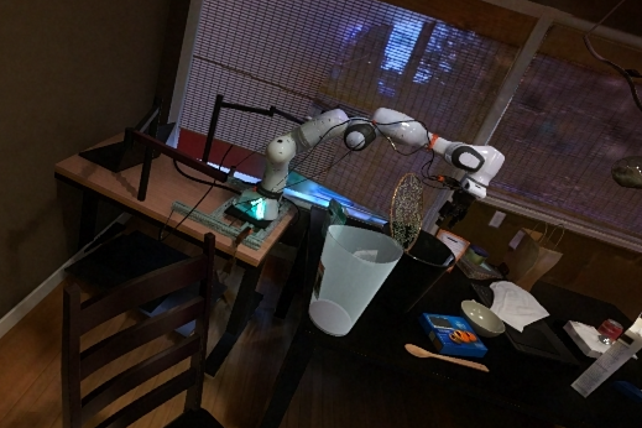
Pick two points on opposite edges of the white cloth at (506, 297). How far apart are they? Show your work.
Actual size ≈ 25.1 cm
Edges: (491, 284), (533, 322)
Apparent size = sqrt((533 - 491)^2 + (322 - 284)^2) = 57 px
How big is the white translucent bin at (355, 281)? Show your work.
Actual size ≈ 35.1 cm
Edges: (341, 335), (368, 230)
Apparent size = sqrt((368 - 341)^2 + (335 - 230)^2) = 108 px
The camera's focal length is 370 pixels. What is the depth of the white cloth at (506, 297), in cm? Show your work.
Distance from the camera = focal length * actual size / apparent size = 370 * 25.1 / 57 = 162.9 cm
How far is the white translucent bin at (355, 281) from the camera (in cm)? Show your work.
Distance from the camera = focal length * actual size / apparent size = 370 * 35.1 / 108 = 120.2 cm
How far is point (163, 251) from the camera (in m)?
2.220
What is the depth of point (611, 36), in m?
2.061
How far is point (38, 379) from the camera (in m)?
1.547
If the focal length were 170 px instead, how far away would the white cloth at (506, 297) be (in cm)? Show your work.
Distance from the camera = focal length * actual size / apparent size = 170 * 25.1 / 57 = 74.9 cm
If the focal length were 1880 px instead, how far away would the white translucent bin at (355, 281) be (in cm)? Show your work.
Distance from the camera = focal length * actual size / apparent size = 1880 * 35.1 / 108 = 611.0 cm
